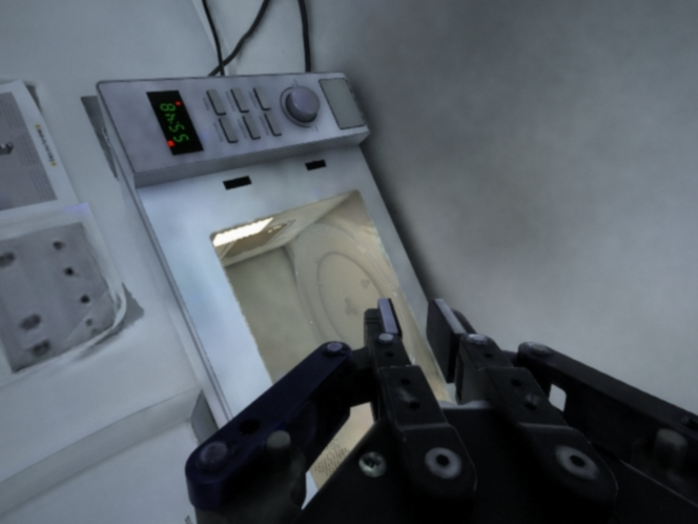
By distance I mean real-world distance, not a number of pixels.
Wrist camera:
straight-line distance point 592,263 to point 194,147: 13in
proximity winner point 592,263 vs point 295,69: point 592,263
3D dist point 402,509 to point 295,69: 20in
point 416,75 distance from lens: 12in
